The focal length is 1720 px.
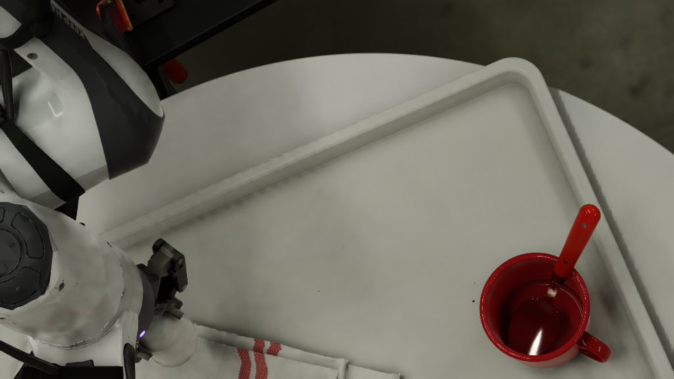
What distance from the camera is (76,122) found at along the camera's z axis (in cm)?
117.3

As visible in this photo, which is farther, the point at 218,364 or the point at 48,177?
the point at 218,364

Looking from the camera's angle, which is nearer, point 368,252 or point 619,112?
point 368,252

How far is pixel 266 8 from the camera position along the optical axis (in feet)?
8.00

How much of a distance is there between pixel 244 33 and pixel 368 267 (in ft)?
3.11

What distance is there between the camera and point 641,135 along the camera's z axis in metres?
1.53

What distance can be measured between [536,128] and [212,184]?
0.30 m

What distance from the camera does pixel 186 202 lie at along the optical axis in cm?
157.2

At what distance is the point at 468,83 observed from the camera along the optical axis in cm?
154.3

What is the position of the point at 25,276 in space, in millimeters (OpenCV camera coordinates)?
(-204, 57, 1125)

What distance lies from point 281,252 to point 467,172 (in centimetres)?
18.5

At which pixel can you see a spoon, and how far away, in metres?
(532,331), 1.492 metres

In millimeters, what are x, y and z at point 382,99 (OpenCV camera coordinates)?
(42, -84, 1590)

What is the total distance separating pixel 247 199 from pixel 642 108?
2.841ft

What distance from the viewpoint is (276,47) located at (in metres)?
2.42

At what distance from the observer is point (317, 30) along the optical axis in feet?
7.92

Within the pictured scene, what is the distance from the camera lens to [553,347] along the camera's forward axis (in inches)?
58.87
